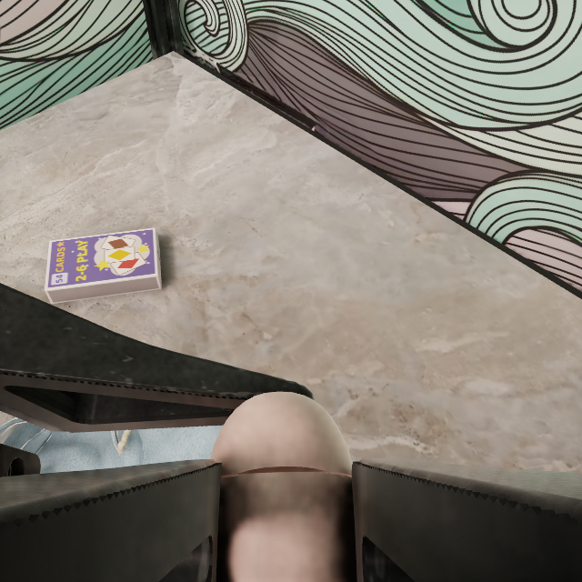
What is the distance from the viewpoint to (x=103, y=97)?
66.2 centimetres

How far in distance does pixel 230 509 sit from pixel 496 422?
0.38 m

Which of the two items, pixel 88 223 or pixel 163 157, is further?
pixel 163 157

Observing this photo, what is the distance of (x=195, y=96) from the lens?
0.67 m

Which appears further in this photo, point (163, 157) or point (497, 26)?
point (163, 157)

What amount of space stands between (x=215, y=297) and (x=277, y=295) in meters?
0.05

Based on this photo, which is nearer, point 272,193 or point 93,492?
point 93,492

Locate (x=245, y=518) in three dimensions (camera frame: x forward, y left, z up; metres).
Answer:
(0.078, 0.006, -0.030)

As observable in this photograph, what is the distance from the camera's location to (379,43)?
554 millimetres

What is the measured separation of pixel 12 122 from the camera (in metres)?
0.69

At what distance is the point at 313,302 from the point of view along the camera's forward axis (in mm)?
484

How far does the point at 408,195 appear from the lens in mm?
565

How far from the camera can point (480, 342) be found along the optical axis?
461 mm

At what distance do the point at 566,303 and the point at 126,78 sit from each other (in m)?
0.53

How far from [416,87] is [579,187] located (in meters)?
0.17

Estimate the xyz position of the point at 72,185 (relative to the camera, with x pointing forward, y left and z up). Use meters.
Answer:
(0.570, 0.210, 0.101)

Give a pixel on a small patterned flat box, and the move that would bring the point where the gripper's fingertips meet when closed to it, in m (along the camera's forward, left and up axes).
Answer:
(95, 265), offset (0.395, 0.158, 0.049)

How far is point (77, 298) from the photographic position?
480mm
